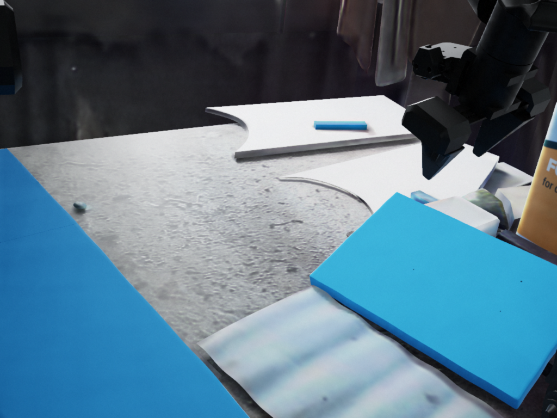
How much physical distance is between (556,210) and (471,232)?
150 mm

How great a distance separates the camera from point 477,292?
28.82 inches

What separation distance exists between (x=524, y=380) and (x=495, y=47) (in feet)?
1.091

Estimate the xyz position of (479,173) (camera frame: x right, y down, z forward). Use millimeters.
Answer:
(346, -60, 1103)

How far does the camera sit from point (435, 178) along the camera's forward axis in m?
1.084

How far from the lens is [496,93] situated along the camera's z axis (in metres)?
0.649

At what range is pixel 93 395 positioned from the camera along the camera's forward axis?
23.12 inches

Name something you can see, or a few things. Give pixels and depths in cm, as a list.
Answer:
- white board [270, 118]: 126.2 cm
- small blue stick [319, 125]: 122.7 cm
- thick blue foam block [456, 308]: 72.0 cm

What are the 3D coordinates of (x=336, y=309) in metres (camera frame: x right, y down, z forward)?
(0.068, 0.118, 0.754)

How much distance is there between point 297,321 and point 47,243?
328mm

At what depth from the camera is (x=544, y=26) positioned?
57.6 centimetres

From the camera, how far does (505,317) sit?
70.3 centimetres

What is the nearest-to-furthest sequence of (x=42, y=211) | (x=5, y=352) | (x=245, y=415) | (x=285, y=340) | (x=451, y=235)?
(x=245, y=415) → (x=5, y=352) → (x=285, y=340) → (x=451, y=235) → (x=42, y=211)

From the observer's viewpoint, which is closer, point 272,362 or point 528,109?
point 272,362

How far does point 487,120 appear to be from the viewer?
750 millimetres

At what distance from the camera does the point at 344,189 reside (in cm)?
104.2

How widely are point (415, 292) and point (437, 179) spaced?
383mm

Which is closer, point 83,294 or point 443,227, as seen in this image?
point 83,294
